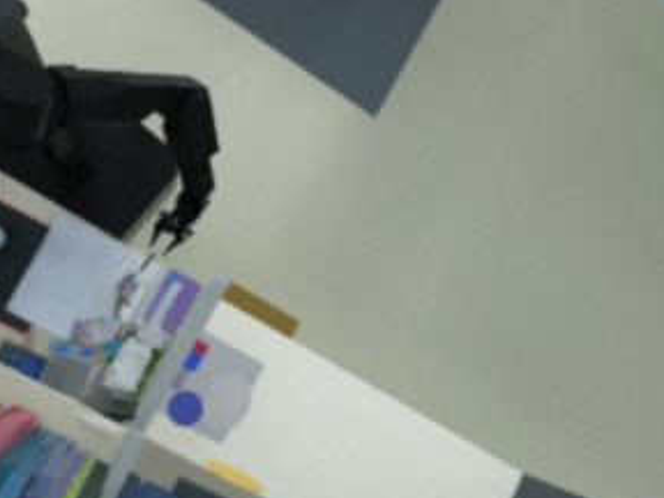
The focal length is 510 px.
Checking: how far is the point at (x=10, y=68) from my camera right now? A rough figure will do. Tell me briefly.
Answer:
81 cm, roughly.
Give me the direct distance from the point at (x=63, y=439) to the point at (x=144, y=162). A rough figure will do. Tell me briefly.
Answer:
~132 cm
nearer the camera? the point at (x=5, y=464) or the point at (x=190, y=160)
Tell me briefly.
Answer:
The point at (x=5, y=464).
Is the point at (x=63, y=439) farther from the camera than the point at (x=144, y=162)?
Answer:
no
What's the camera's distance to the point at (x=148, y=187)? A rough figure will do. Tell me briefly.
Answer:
Approximately 194 cm.
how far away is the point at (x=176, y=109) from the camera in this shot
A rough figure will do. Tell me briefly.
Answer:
That's 107 cm.
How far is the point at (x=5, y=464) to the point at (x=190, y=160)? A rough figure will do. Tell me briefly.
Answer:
That's roughly 74 cm.
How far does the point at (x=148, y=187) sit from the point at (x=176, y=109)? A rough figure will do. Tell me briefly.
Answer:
approx 95 cm
